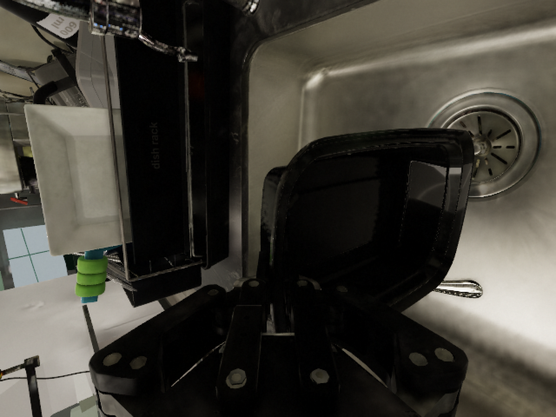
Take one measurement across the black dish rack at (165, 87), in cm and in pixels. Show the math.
True size: about 16.5 cm
Edge pixels: (111, 140), (229, 140)
Size in pixels = 229 - 111 = 118 px
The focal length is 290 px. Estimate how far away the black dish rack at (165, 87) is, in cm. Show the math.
Depth = focal length * true size / size in pixels = 290 * 16.5 / 118 = 40.6 cm
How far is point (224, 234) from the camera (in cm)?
50.3
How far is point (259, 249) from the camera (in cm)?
51.7
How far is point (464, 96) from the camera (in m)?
0.336
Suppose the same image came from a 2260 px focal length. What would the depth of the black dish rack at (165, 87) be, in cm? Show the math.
Depth = focal length * true size / size in pixels = 2260 * 16.5 / 118 = 316.0 cm
